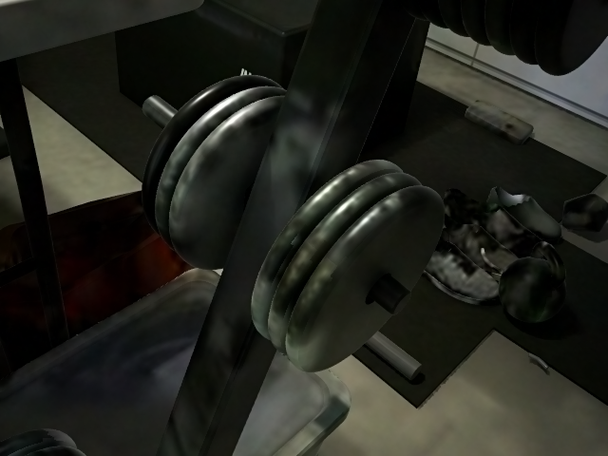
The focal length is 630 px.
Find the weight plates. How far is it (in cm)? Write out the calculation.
Location: (360, 226)
Edge pixels: (271, 342), (421, 184)
Span in pixels = √((421 - 271)² + (342 - 184)²) = 218 px
True span ≈ 14.7 cm
Distance = focal length × true span / span in pixels = 630 × 14.7 / 218 = 42.5 cm
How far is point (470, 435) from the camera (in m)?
1.305
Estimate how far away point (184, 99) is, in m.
1.888
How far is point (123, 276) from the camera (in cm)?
116.9
